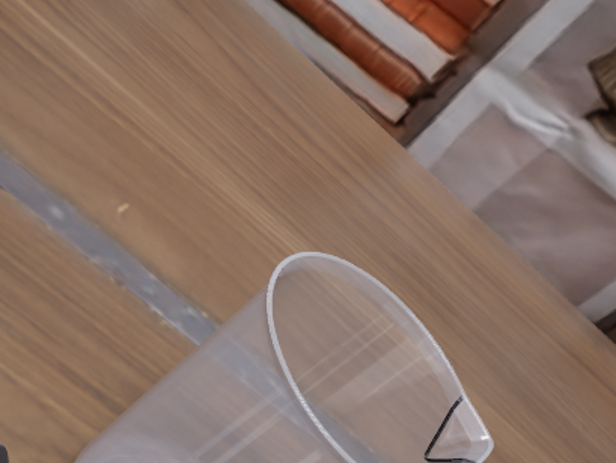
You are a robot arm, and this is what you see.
The 3D distance between the point at <115, 207> and the point at <386, 202> comes to 21 centimeters.
The distance between the camera and the point at <27, 350> comes out to 34 centimeters.
The distance between the lens and the point at <386, 202> is 59 centimeters.
The distance between the lens and the point at <32, 142> is 41 centimeters.
The z-distance from the camera to the point at <119, 394> is 36 centimeters.
In camera coordinates, the point at <115, 207> has a depth of 42 centimeters.
Between the point at <131, 318> and the point at <419, 91>, the nearer to the camera turns out to be the point at <131, 318>.
